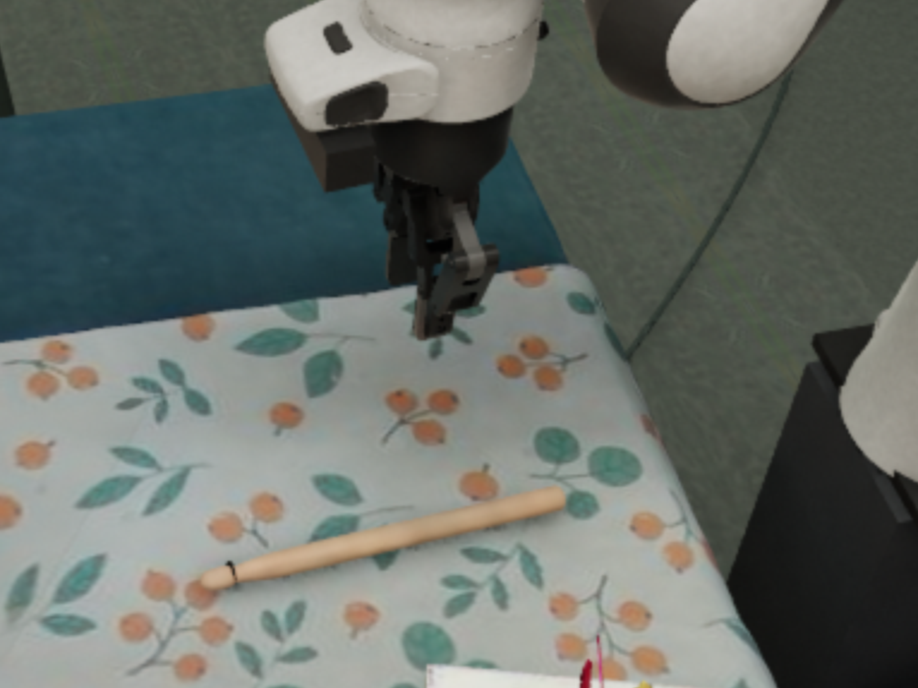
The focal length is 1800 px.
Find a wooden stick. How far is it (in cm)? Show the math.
Pixel: (435, 523)
Edge pixels: (201, 582), (565, 496)
Size in pixels = sqrt((565 - 201)**2 + (582 - 496)**2) = 374 px
True size ~ 23.5 cm
Depth = focal length * true size / size in pixels = 1800 * 23.5 / 374 = 113.1 cm
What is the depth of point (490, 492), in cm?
114.6
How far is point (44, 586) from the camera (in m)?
1.089
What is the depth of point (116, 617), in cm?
107.6
